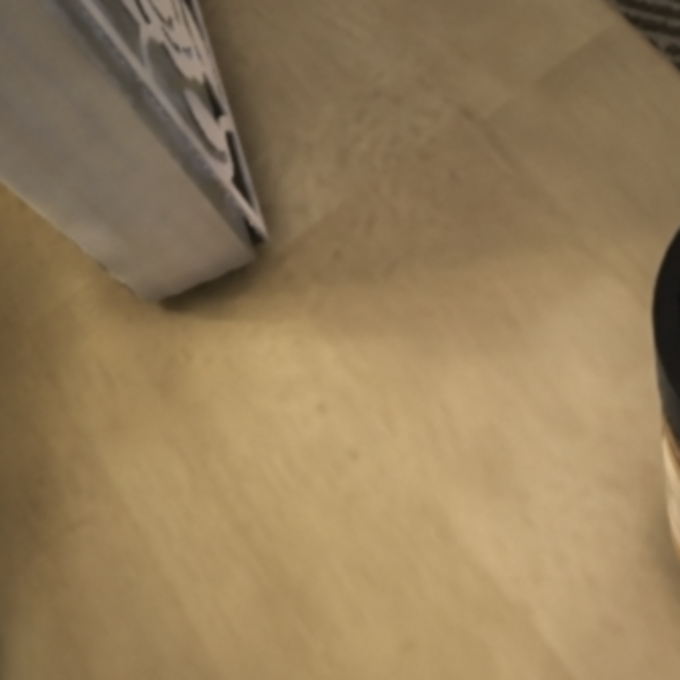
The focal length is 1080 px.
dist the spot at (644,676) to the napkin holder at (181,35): 0.185m
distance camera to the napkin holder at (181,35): 0.273m
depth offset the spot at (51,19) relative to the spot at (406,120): -0.096m
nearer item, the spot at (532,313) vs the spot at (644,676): the spot at (644,676)
